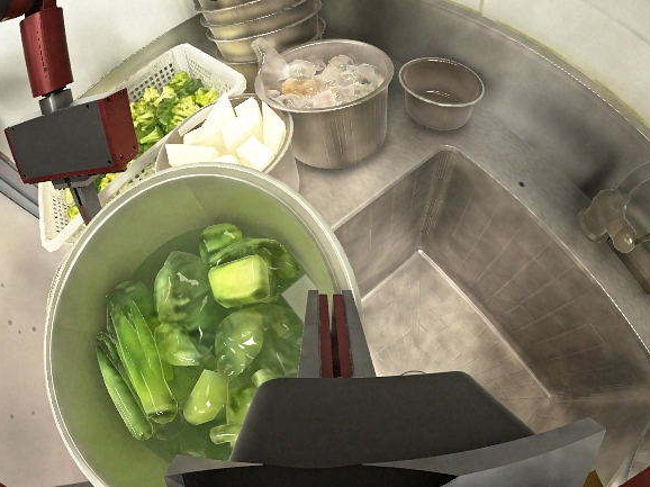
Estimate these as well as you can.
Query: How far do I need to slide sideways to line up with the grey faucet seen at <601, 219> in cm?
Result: right: 36.3 centimetres
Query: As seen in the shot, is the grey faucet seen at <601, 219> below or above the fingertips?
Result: above
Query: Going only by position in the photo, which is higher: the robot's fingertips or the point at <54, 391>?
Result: the robot's fingertips
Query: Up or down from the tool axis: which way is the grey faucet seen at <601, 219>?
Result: down
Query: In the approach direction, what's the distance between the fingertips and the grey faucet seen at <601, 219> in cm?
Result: 19.0 centimetres
